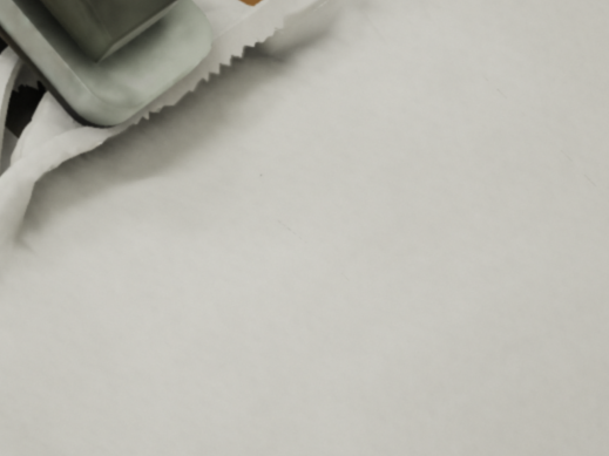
The point at (x=79, y=33) has a depth from the camera of 508 mm.
The point at (x=282, y=87) has a depth from the camera of 534 mm.
The point at (x=584, y=334) has a depth from the camera of 530 mm.
The point at (x=175, y=359) has a depth from the camera of 504 mm.
